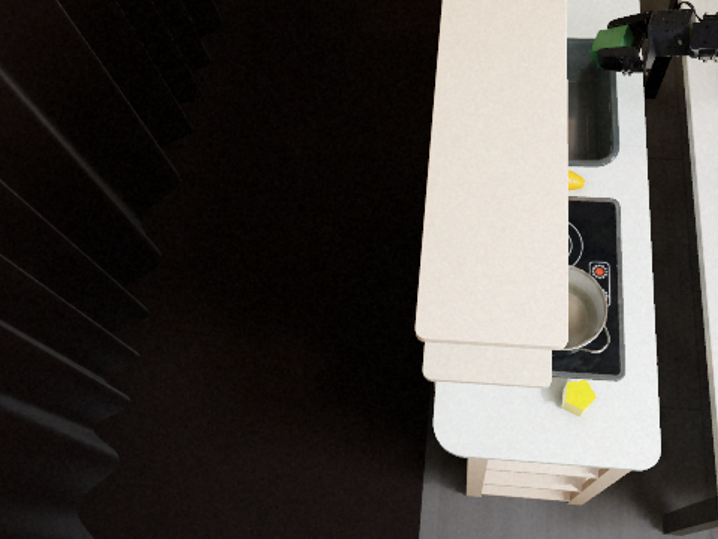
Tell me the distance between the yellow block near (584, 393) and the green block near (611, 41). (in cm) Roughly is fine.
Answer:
~43 centimetres
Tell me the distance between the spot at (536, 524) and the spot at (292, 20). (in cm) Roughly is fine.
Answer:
~142 centimetres
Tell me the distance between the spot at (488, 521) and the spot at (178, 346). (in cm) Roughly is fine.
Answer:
~77 centimetres
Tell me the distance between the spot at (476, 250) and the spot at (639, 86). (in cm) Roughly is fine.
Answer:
~68 centimetres
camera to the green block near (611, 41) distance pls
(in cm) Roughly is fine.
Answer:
Close to 84 centimetres.
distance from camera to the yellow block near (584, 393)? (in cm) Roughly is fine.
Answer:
Somewhere near 90 centimetres.
